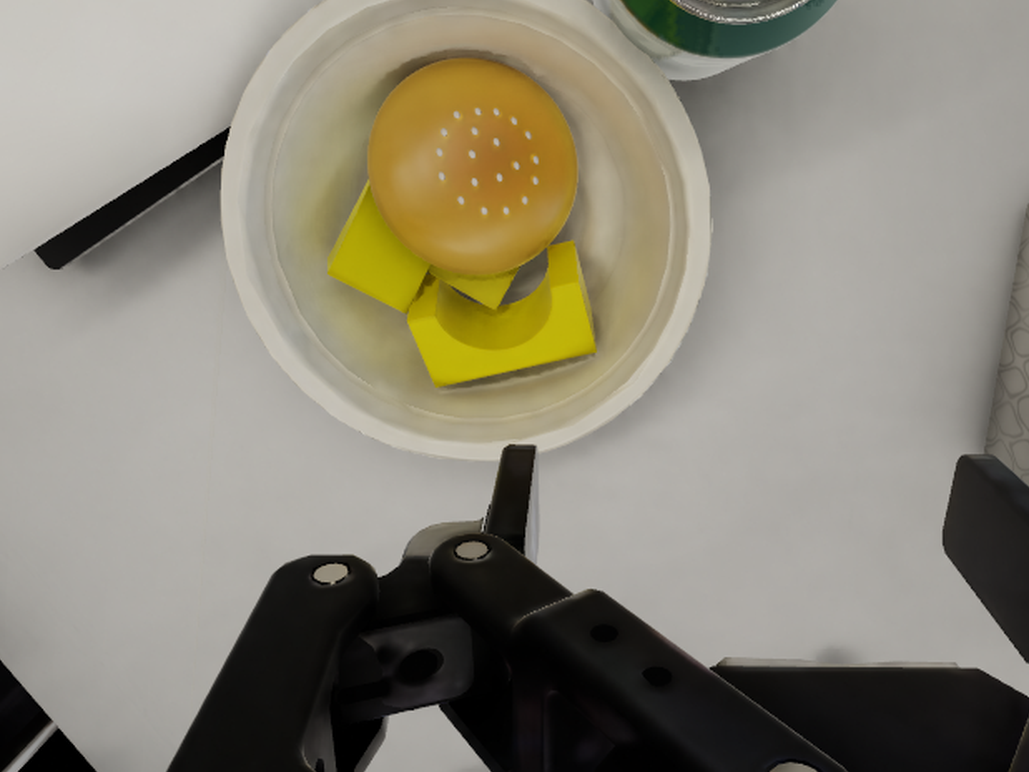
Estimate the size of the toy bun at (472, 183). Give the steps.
Real size ~ 7.2 cm
Edge pixels: (472, 56), (472, 274)
Size in the image = 274 - 56 = 218 px
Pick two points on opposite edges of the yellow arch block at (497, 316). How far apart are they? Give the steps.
Real size ~ 6.2 cm
Edge pixels: (413, 336), (588, 295)
Size in the image = sqrt((588 - 413)**2 + (336 - 295)**2) = 180 px
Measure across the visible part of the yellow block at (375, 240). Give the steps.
Real size ~ 3.3 cm
Edge pixels: (344, 225), (428, 267)
Size in the image = sqrt((428 - 344)**2 + (267 - 225)**2) = 94 px
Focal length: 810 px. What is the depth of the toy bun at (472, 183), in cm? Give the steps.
Distance = focal length * real size / size in the image = 810 * 7.2 / 218 = 26.8 cm
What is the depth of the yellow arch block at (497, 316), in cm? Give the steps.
Distance = focal length * real size / size in the image = 810 * 6.2 / 180 = 27.9 cm
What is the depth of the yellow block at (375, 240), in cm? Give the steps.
Distance = focal length * real size / size in the image = 810 * 3.3 / 94 = 28.4 cm
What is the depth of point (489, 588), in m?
0.106
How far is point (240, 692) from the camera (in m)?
0.087
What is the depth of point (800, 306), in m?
0.324
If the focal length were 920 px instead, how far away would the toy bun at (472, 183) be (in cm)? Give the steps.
Distance = focal length * real size / size in the image = 920 * 7.2 / 218 = 30.4 cm
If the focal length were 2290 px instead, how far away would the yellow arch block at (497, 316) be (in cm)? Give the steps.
Distance = focal length * real size / size in the image = 2290 * 6.2 / 180 = 78.9 cm
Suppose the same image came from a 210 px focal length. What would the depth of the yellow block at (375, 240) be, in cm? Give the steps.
Distance = focal length * real size / size in the image = 210 * 3.3 / 94 = 7.4 cm
